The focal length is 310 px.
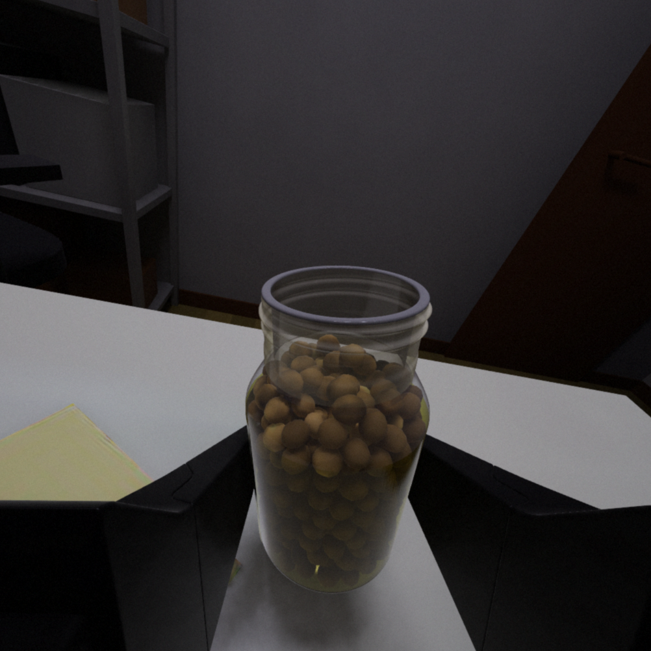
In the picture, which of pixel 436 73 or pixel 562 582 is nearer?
pixel 562 582

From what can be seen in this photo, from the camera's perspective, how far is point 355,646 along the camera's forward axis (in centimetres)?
10.5

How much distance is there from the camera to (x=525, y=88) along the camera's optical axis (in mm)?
1191

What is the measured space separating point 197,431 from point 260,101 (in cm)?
126.7

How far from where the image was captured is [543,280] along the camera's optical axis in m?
1.57

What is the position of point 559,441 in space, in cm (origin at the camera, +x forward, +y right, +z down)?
(24.3, 16.9, 8.8)

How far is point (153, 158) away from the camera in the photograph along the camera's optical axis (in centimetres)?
106.8

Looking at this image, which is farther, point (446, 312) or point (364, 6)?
point (446, 312)

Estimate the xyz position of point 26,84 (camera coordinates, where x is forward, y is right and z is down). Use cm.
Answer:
(72.7, -72.8, -57.4)

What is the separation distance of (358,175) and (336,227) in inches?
8.08

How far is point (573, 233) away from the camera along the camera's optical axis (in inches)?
57.33

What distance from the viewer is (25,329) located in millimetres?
178

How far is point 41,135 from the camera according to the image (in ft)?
2.56

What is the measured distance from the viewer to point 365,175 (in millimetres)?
1277

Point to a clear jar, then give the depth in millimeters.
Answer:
(359, 387), 59 millimeters

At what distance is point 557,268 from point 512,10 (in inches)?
37.34

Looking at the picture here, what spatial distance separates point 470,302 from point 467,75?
891mm

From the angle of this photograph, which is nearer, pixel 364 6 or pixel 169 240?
pixel 364 6
